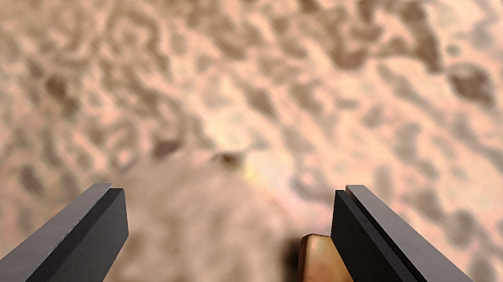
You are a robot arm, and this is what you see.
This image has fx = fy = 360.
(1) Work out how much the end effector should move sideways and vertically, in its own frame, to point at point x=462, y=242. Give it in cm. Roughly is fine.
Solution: It's 10cm right and 5cm down in the gripper's frame.
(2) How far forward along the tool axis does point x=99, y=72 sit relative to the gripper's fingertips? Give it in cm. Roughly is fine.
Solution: About 11cm along the axis.
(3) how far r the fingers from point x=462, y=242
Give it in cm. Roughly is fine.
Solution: That's about 13cm.
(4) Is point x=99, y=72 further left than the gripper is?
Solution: Yep
